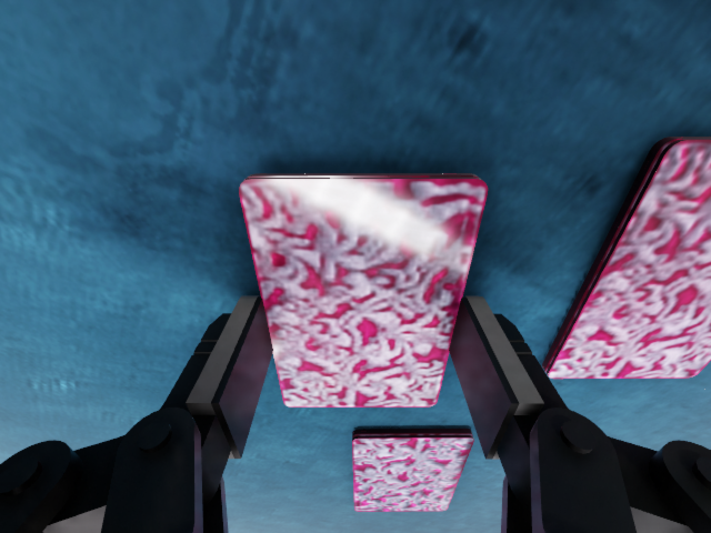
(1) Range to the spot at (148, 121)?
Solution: Approx. 2.9 in
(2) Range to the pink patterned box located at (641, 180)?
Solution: Approx. 3.1 in
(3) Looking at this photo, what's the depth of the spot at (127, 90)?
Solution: Approx. 2.8 in
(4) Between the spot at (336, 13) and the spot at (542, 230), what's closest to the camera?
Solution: The spot at (336, 13)
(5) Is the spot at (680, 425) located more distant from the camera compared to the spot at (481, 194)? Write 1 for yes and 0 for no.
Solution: 1
